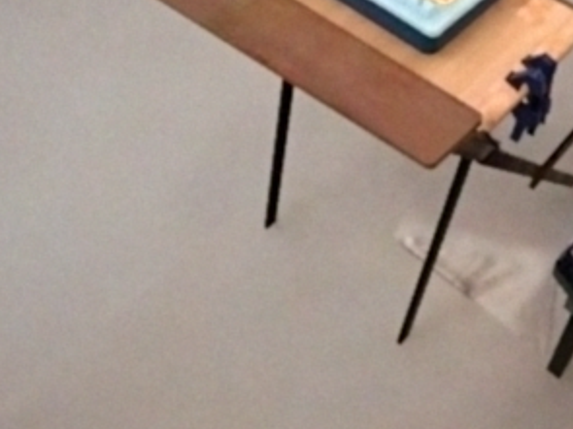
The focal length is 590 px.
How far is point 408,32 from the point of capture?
1.023m

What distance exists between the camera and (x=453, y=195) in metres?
1.161

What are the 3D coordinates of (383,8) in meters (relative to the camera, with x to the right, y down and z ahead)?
(0.164, -0.366, 1.036)

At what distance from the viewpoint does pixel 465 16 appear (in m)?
1.016

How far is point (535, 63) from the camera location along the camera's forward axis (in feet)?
3.113

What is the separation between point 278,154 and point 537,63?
2.571 ft

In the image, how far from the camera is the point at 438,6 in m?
0.965

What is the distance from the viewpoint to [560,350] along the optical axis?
3.987 ft

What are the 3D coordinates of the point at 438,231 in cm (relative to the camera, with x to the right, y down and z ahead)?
(31.1, 4.1, 123.9)

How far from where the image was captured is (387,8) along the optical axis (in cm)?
101.7

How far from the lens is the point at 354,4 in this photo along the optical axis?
1111mm
